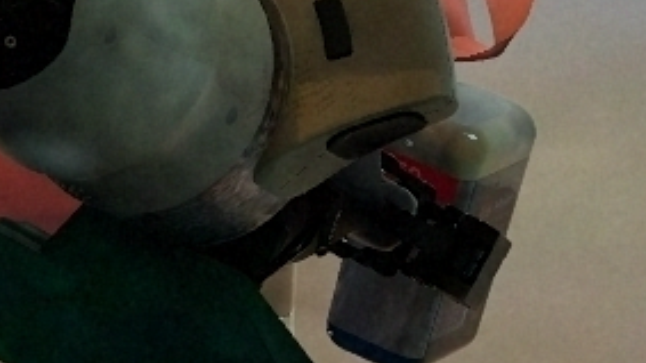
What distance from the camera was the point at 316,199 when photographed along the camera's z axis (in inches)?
71.80

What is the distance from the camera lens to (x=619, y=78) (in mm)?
2491

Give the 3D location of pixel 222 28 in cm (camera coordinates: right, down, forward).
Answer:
(-3.1, -4.7, 174.7)

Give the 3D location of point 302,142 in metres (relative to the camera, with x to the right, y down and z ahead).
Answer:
(-0.006, -0.012, 1.780)

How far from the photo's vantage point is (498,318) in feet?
7.59

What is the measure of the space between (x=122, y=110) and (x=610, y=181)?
2.397 ft

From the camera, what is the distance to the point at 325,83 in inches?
70.22

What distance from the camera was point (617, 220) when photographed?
2.39 m

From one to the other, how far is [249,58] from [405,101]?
0.05m

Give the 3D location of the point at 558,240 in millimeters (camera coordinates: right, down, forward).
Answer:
(98, 25, 2370)

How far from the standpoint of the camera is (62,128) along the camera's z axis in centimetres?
170.2

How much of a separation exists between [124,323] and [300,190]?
73 mm

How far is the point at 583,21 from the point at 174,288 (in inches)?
29.14

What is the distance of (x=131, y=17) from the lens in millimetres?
1689

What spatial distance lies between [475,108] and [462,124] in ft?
0.06

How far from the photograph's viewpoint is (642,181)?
241.6 cm

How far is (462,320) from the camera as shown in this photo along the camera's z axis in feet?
6.56

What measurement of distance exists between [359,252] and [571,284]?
445mm
